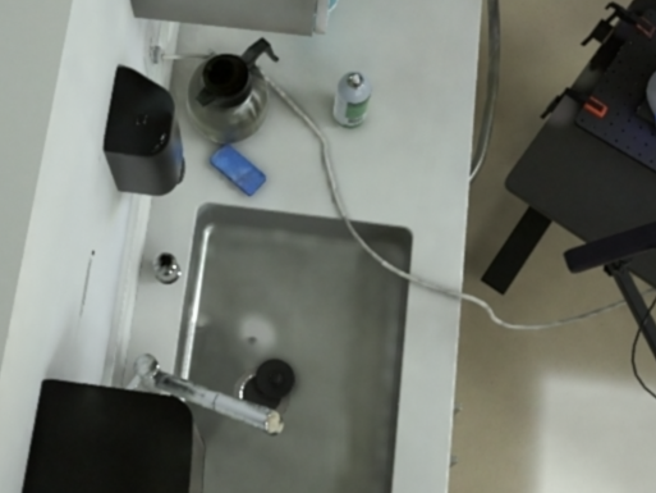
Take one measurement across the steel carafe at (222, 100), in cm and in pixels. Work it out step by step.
Actual size ≈ 16.5 cm
Endpoints: (188, 113), (265, 84)
Size in the image = √((265 − 188)² + (113 − 84)²) = 82 px
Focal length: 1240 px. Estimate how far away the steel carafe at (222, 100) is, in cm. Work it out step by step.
Depth = focal length × actual size / size in the image = 1240 × 16.5 / 82 = 249.5 cm
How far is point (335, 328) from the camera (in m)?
2.510
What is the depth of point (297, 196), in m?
2.461
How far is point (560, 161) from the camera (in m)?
2.467
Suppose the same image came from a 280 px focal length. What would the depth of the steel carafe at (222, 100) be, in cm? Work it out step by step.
Depth = focal length × actual size / size in the image = 280 × 16.5 / 82 = 56.3 cm
